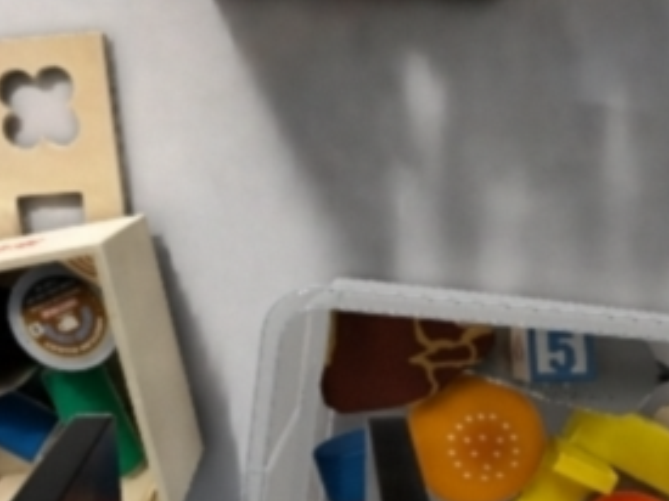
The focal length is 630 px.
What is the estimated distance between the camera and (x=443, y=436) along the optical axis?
319 mm

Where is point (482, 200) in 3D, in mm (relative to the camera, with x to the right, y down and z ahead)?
(73, -25, 316)

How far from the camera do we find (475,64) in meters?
0.304

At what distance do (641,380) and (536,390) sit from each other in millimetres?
51

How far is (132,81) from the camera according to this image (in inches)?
12.05

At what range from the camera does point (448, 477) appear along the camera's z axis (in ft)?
1.061

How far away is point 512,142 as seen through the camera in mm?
311

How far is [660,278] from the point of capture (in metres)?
0.323

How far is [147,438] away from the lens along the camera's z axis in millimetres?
272

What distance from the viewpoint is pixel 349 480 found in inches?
12.36

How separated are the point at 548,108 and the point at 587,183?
42 mm

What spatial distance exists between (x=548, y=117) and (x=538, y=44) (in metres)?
0.035

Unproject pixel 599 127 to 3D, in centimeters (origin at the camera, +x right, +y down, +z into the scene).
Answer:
(12.8, -6.0, 30.9)

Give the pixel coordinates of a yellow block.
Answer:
[602, 436]
